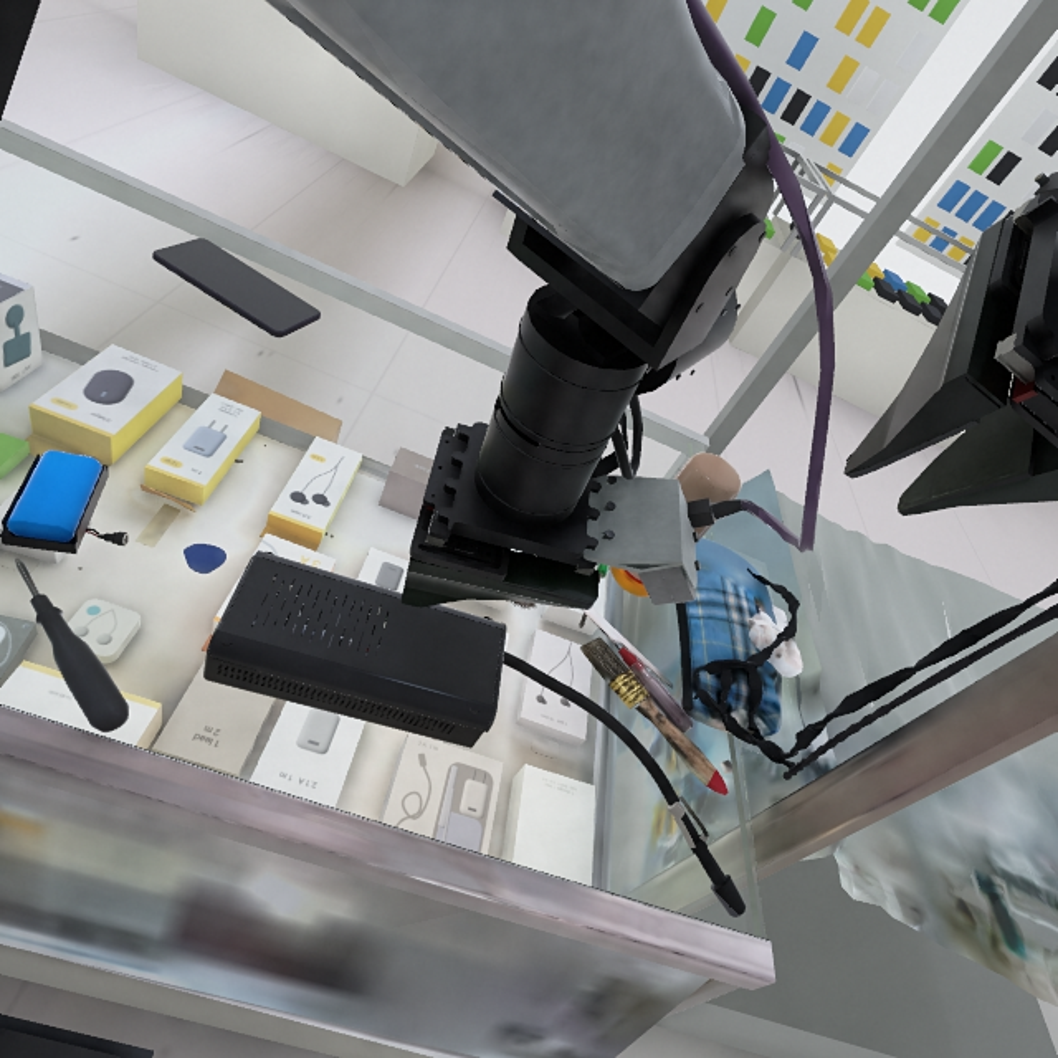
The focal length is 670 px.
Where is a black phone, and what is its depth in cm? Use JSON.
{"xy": [222, 268], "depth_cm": 71.7}
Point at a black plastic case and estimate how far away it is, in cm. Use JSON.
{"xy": [427, 671], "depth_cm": 43.9}
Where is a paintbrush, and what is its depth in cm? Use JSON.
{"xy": [604, 655], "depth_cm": 56.3}
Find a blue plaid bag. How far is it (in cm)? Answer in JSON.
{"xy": [728, 686], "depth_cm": 53.6}
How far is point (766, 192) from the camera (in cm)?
22.2
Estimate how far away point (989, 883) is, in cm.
63.9
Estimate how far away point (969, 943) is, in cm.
58.3
